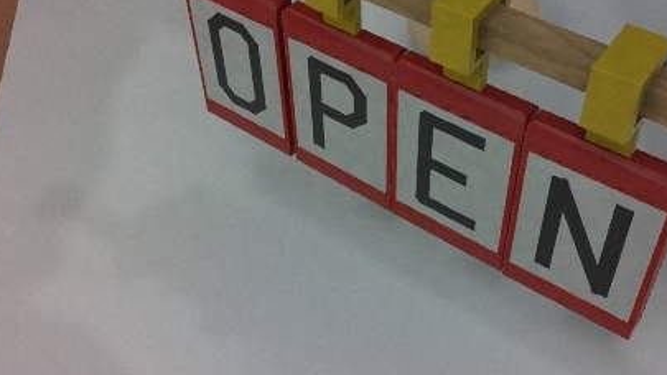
**Question:** How far off is point (x=257, y=22) from whoever took this picture? Measure in millimeters. Reply in plain English.
**Answer:** 279mm.

**Question:** Point (x=424, y=96) and point (x=155, y=186): which one is nearer to the camera? Reply in plain English.
**Answer:** It's point (x=424, y=96).

**Question:** Between point (x=257, y=22) and point (x=336, y=237), what's the distance? Measure in millimeters. Reply in plain English.
**Answer:** ~98mm

**Question:** Is point (x=463, y=273) out past 510mm from the camera?
**Answer:** No.

